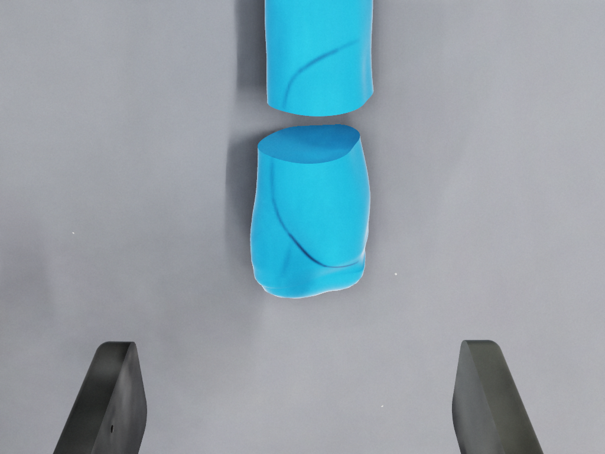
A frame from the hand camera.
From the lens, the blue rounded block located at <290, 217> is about 15.5 centimetres away.
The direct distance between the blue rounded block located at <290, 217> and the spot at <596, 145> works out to 9.0 centimetres.
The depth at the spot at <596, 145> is 17.2 centimetres.
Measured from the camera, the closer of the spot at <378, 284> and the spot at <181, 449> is the spot at <378, 284>.
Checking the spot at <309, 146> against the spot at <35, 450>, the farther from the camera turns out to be the spot at <35, 450>.
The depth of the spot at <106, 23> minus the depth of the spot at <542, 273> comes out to -3.9 centimetres.
